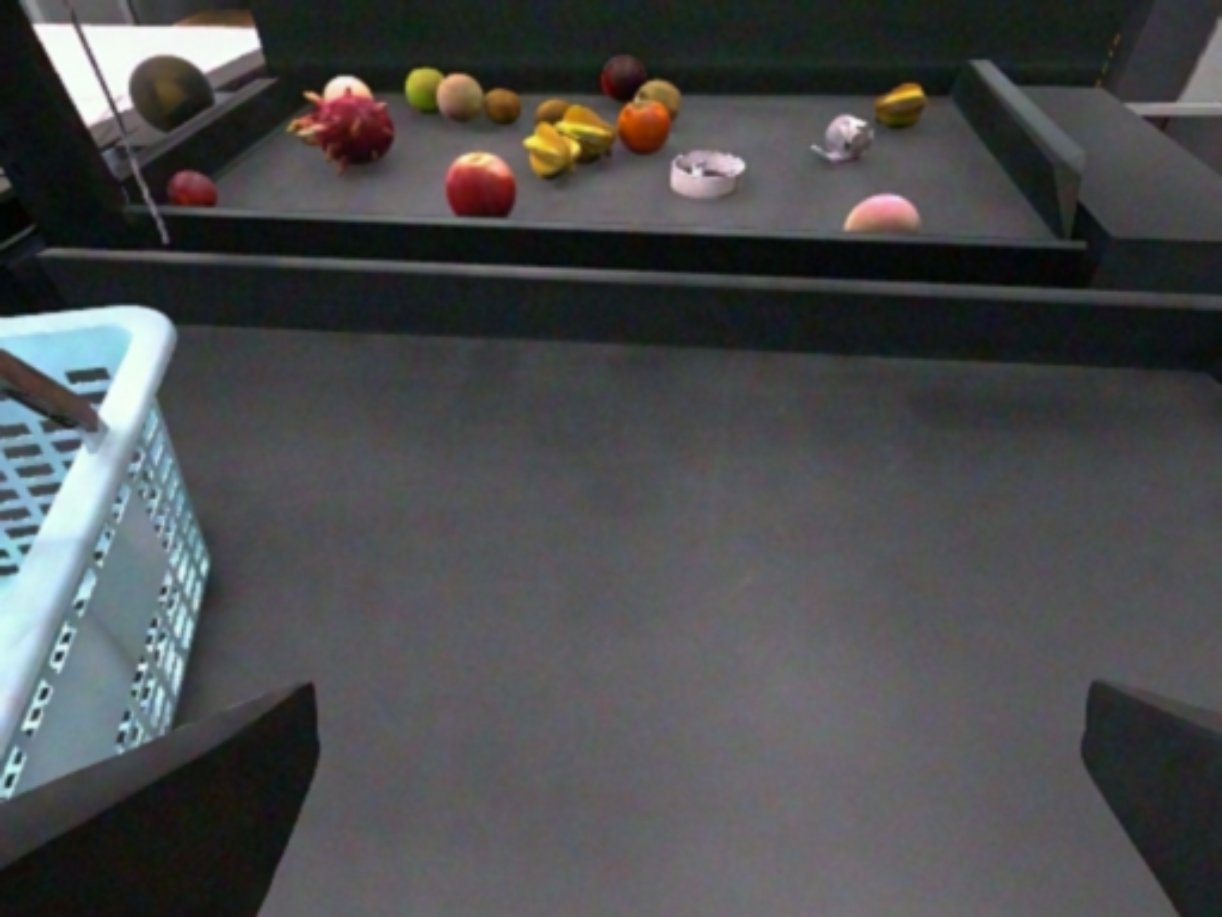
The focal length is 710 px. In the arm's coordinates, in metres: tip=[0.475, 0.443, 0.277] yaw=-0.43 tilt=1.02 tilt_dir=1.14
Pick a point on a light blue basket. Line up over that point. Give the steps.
Light blue basket: pixel (101, 688)
Spot straight below the gripper: below the image
Gap right in the image ≈ -0.263 m
Gap up in the image ≈ 0.147 m
Image right, in the arm's axes = (cos(yaw), sin(yaw)) = (cos(-0.43), sin(-0.43)) = (0.909, -0.417)
Image up, in the arm's axes = (-sin(yaw), cos(yaw)) = (0.417, 0.909)
Move = gap right × image right + gap up × image up = -0.263 × (0.909, -0.417) + 0.147 × (0.417, 0.909) = (-0.178, 0.243) m
Goal = tip + move = (0.475, 0.443) + (-0.178, 0.243) = (0.297, 0.686) m
Length of the move = √((-0.178)² + 0.243²) = 0.301 m
Already lined up (within 0.02 m)? 0.301 ≥ 0.02, so no
